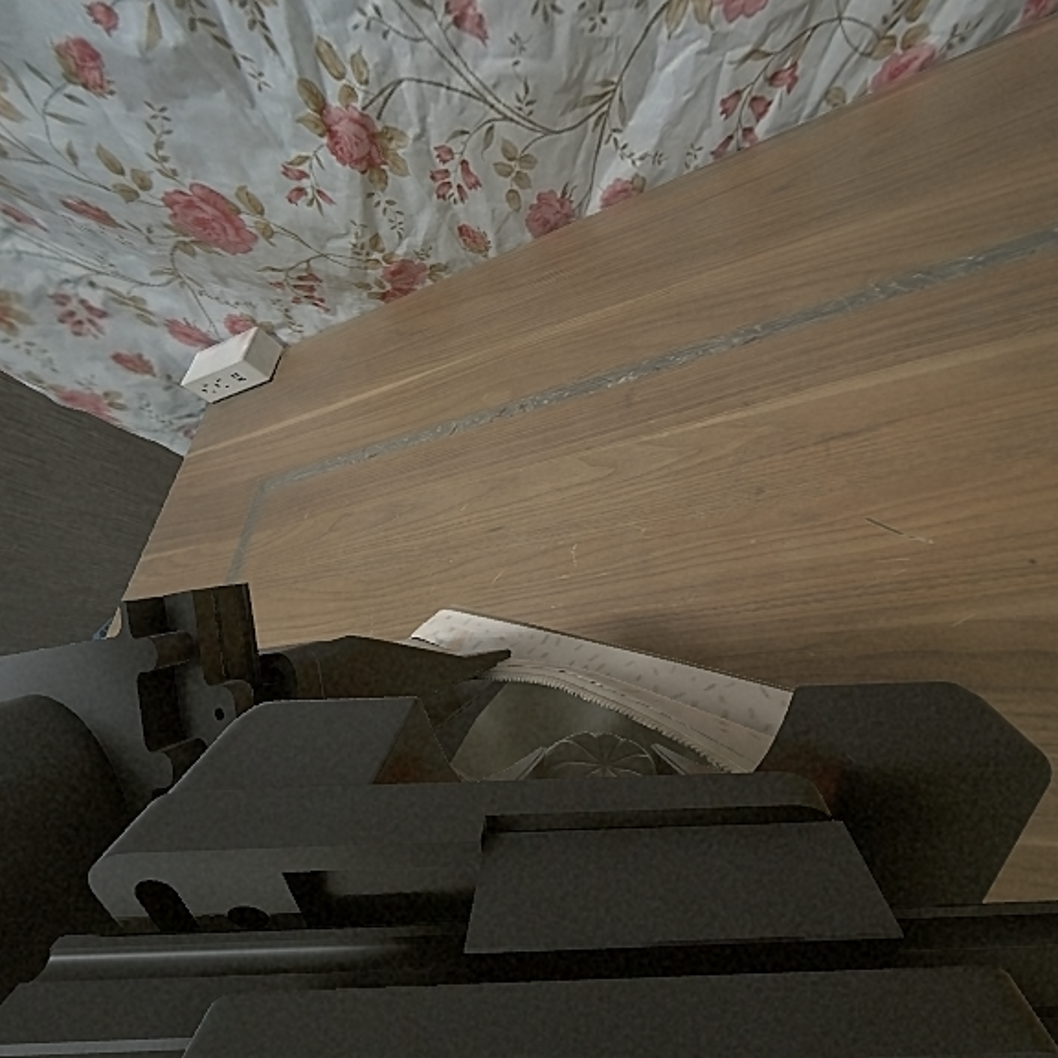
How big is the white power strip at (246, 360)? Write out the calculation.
True size ≈ 15.5 cm
Opposite edges: (185, 387), (280, 346)
Size in pixels = √((280 - 185)² + (387 - 346)²) = 103 px
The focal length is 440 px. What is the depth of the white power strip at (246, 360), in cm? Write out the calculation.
Distance = focal length · true size / size in pixels = 440 · 15.5 / 103 = 66.2 cm
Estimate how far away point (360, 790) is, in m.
0.04
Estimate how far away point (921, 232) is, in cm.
36.2
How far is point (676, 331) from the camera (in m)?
0.42
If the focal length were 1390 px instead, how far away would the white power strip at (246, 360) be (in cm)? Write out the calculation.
Distance = focal length · true size / size in pixels = 1390 · 15.5 / 103 = 209.2 cm
